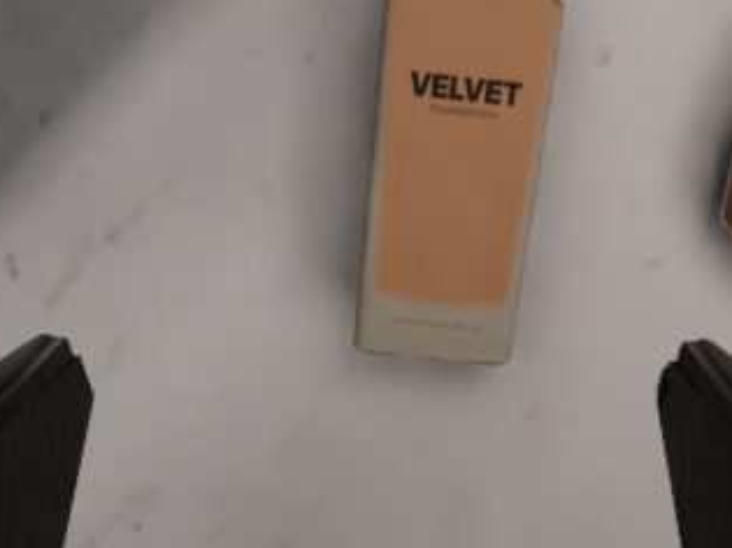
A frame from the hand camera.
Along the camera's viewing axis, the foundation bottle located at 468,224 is 9.2in out.
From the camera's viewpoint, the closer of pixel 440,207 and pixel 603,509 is pixel 440,207.
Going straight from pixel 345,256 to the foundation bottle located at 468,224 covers 1.5in.
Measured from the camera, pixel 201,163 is 10.3in away.
